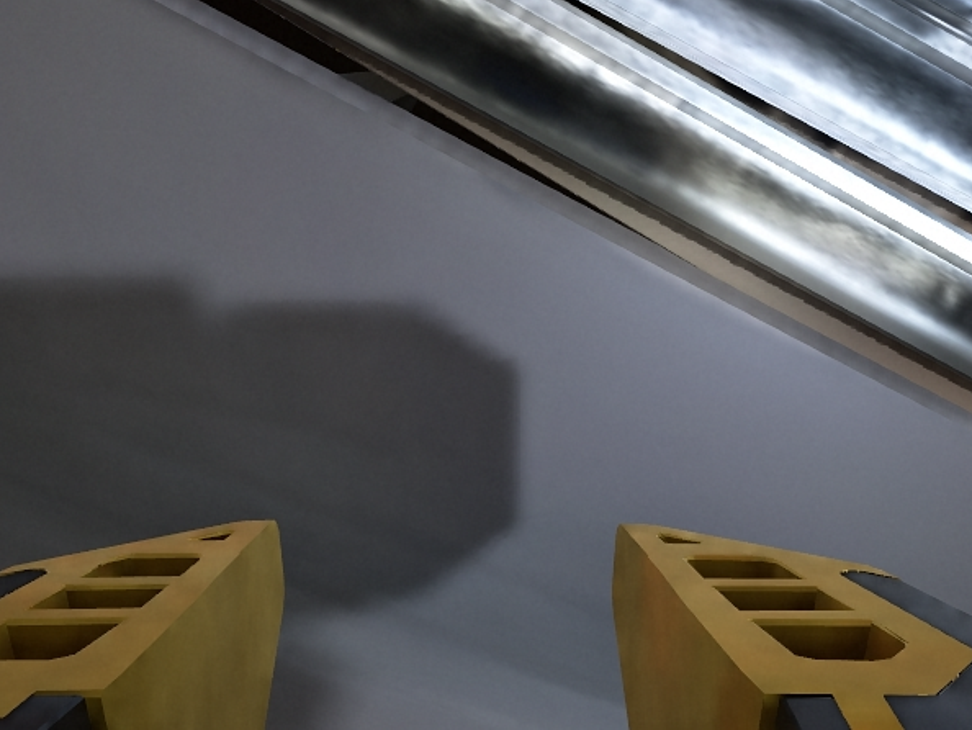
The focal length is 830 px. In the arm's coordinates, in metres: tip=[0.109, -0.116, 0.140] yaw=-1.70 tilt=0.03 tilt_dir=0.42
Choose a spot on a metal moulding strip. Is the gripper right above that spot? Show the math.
Metal moulding strip: pixel (699, 149)
Spot straight below the gripper: (453, 447)
Offset right in the image ≈ 0.048 m
Offset up in the image ≈ 0.055 m
Image right, in the arm's axes = (cos(yaw), sin(yaw)) = (cos(-1.70), sin(-1.70)) = (-0.129, -0.992)
Image up, in the arm's axes = (-sin(yaw), cos(yaw)) = (0.992, -0.129)
Move = offset right × image right + offset up × image up = 0.048 × (-0.129, -0.992) + 0.055 × (0.992, -0.129) = (0.048, -0.055) m
New position = tip + move = (0.109, -0.116) + (0.048, -0.055) = (0.157, -0.171) m
Length of the move = √(0.048² + (-0.055)²) = 0.073 m
Lined up (within 0.02 m)? 0.073 ≥ 0.02, so no
